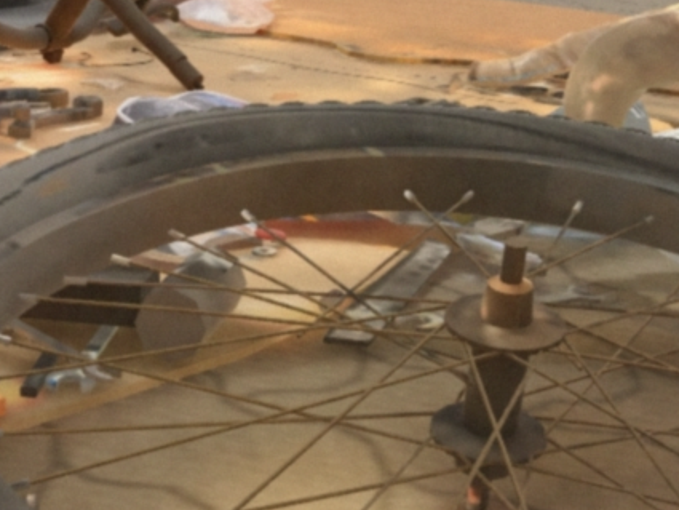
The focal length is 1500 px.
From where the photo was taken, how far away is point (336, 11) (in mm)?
2134

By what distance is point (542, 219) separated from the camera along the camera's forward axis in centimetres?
90.3

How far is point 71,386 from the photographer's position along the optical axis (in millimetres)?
808

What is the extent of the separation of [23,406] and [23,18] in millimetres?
1197

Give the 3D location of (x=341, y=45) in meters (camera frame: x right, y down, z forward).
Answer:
(0.002, -0.262, 1.863)

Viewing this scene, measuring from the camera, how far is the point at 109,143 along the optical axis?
0.83m

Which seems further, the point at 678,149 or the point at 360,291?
the point at 360,291

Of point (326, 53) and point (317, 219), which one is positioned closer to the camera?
point (317, 219)

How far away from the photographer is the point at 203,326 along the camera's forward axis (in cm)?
83.6

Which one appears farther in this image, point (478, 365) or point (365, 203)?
point (365, 203)

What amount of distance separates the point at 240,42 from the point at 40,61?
300mm

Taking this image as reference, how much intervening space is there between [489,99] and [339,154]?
780 mm

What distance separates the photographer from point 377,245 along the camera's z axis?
109.1cm

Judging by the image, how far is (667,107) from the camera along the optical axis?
65.09 inches

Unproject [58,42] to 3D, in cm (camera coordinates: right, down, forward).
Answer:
(-31.3, -23.7, 165.8)

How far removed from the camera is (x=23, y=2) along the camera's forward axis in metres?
1.99

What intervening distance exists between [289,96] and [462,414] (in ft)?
3.05
